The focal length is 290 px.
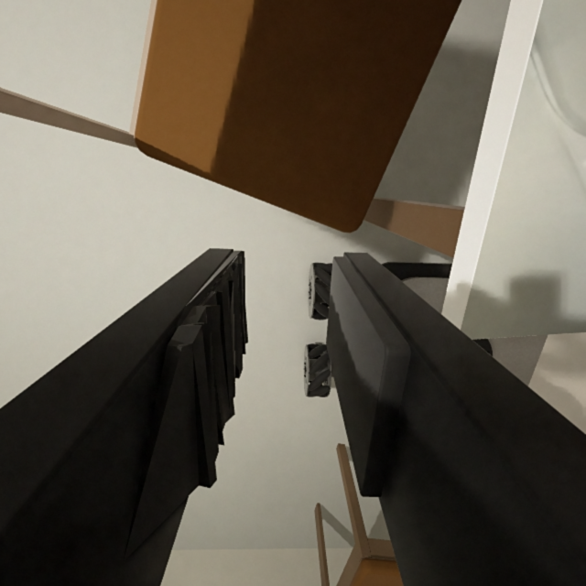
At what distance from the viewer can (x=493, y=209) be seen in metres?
0.214

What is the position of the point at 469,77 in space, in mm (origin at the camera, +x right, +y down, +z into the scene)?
(502, -614, 822)

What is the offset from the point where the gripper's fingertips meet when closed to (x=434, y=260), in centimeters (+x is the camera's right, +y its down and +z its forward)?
(49.4, -11.6, 92.5)

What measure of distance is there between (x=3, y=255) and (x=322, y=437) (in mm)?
1364

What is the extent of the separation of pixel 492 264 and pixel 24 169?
1211 mm

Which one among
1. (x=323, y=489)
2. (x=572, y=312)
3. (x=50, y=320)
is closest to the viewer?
(x=572, y=312)

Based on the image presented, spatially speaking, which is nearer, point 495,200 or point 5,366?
point 495,200

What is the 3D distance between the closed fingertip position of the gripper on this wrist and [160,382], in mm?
51

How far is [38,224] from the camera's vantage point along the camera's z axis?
92.5 cm

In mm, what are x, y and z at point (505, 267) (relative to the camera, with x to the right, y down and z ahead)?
(170, -20, 230)

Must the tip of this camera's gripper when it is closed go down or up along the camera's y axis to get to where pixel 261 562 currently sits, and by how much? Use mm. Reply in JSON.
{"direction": "down", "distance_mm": 1368}

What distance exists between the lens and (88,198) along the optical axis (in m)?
0.902

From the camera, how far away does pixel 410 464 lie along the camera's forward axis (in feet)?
0.112

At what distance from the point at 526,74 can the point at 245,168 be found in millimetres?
365

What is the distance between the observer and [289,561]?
1.476 meters

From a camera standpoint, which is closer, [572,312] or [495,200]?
[495,200]

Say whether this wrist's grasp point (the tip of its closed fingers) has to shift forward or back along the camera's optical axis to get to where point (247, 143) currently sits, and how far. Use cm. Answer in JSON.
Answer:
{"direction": "forward", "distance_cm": 37.2}

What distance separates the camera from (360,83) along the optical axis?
42.9cm

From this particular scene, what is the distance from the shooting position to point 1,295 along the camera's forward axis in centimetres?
100.2

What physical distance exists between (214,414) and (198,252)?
3.239 ft

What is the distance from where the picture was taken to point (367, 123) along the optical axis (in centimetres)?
44.8

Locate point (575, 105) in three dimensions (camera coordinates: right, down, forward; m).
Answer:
(0.188, -0.125, 0.192)

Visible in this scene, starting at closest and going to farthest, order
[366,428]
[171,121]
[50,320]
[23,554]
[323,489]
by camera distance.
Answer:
1. [23,554]
2. [366,428]
3. [171,121]
4. [50,320]
5. [323,489]

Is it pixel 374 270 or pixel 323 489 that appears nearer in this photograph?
pixel 374 270

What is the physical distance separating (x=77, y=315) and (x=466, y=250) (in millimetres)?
1221

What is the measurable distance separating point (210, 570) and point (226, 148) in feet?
6.230

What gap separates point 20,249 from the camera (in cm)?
95.0
